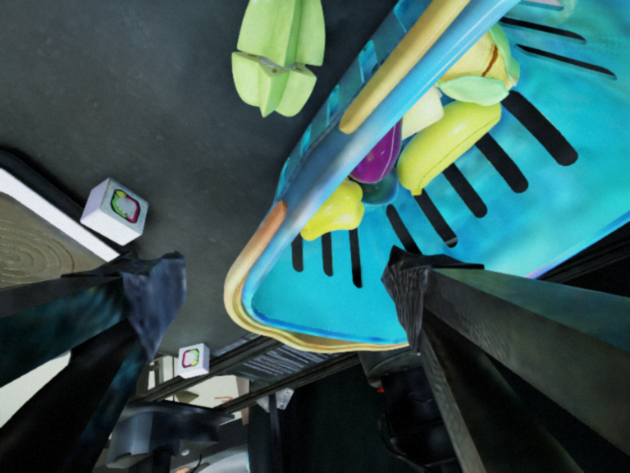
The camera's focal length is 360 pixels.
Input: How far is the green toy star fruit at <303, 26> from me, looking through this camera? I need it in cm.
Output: roughly 19.6 cm
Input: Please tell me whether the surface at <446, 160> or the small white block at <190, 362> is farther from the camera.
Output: the small white block at <190, 362>
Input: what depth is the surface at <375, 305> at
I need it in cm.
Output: roughly 30.2 cm
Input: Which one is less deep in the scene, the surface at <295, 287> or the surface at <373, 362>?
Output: the surface at <295, 287>
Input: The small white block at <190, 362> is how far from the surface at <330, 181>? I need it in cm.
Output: roughly 44.3 cm
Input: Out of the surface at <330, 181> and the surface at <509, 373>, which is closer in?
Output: the surface at <330, 181>
